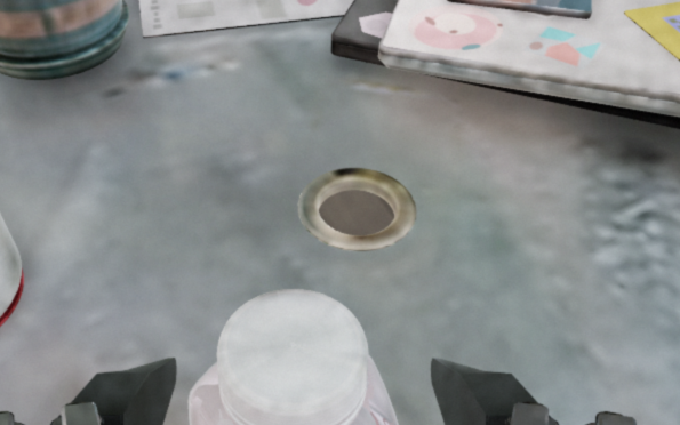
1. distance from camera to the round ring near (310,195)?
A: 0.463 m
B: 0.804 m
A
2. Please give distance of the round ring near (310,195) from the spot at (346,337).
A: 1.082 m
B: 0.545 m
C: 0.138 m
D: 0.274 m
D
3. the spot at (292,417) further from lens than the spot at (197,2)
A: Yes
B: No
B
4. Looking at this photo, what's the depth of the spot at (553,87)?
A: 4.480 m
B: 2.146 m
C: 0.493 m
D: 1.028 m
C
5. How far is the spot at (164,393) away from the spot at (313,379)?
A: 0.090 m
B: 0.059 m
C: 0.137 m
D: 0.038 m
D
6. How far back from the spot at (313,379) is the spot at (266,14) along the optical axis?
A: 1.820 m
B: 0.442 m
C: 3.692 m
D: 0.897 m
B
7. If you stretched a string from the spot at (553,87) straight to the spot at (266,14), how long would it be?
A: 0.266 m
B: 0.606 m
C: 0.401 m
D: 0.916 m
A
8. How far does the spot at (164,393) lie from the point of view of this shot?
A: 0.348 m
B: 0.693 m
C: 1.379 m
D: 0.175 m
D
